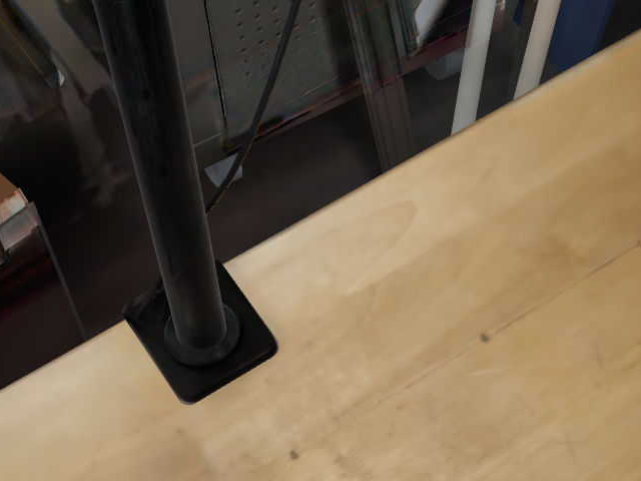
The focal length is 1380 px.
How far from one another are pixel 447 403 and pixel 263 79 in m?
0.954

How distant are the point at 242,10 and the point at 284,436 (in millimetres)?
872

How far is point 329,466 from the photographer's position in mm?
894

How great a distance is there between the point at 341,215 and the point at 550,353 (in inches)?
7.12

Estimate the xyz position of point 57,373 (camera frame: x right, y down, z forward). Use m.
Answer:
(-0.179, 0.090, 0.939)

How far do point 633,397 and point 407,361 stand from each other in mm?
151

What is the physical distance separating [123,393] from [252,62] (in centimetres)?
89.7

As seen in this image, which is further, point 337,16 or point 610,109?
point 337,16

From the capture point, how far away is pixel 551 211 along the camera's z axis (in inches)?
38.96

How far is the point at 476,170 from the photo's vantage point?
1.012 metres

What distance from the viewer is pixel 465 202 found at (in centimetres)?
99.7

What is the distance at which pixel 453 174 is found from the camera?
3.316 feet

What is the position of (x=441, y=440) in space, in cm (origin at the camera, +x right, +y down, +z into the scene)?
(7.9, 13.0, 90.0)

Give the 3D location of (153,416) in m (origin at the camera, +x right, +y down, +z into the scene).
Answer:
(-0.111, 0.117, 0.918)

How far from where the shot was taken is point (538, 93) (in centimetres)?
104.7

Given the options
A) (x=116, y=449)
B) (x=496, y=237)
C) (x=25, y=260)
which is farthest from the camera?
(x=25, y=260)

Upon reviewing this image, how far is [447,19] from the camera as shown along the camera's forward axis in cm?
191.1

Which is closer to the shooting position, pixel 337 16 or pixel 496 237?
pixel 496 237

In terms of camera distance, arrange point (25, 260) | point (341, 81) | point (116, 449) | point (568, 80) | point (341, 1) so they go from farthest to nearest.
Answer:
point (341, 81), point (341, 1), point (25, 260), point (568, 80), point (116, 449)

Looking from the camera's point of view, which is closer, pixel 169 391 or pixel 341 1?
pixel 169 391

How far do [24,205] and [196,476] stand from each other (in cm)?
47.2

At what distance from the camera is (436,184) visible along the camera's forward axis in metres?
1.007

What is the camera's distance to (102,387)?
932 mm
